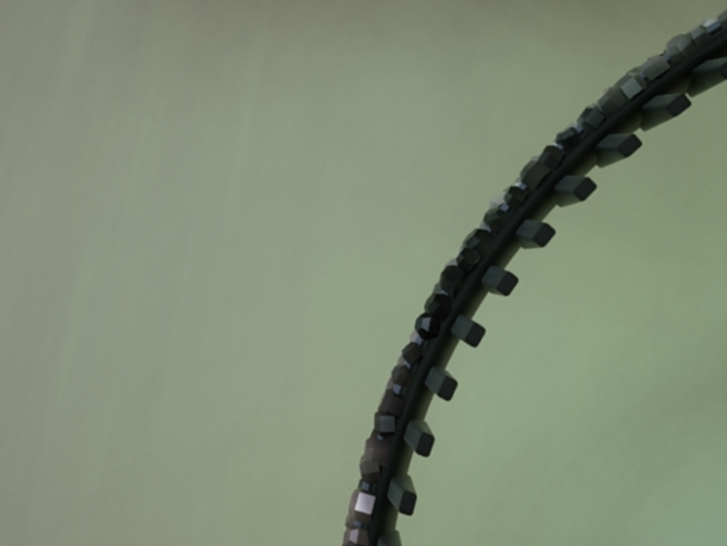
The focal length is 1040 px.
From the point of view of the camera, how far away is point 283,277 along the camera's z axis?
26.4cm

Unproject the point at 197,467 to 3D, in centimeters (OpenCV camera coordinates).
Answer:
(-4.0, 4.7, 25.1)

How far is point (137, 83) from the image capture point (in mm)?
316

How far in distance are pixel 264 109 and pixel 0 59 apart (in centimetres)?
11.3

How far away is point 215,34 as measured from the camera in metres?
0.311

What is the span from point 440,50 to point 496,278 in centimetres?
19.1

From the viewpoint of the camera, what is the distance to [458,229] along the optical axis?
250 mm

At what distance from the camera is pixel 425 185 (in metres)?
0.259

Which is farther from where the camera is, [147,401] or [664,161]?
[147,401]

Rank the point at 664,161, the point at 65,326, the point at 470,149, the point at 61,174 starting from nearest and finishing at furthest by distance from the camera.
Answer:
the point at 664,161 → the point at 470,149 → the point at 65,326 → the point at 61,174

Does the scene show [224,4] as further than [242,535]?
Yes

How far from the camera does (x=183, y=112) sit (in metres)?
0.303

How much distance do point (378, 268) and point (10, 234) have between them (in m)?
0.124

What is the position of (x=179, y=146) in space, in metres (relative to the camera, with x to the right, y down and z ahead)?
(-0.053, -0.036, 0.298)

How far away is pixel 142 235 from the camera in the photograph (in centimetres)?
28.9

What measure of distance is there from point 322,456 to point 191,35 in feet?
0.471

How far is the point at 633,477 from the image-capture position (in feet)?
0.688
